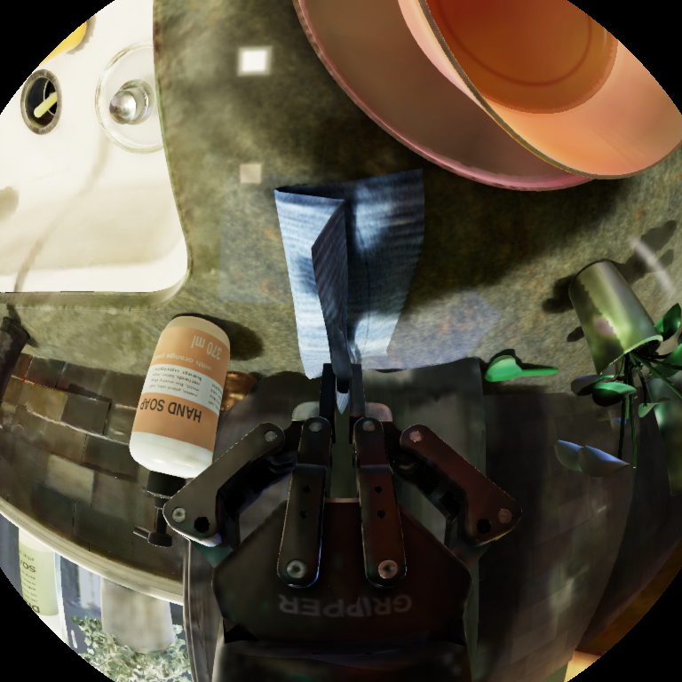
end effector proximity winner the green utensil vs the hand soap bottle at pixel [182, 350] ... hand soap bottle
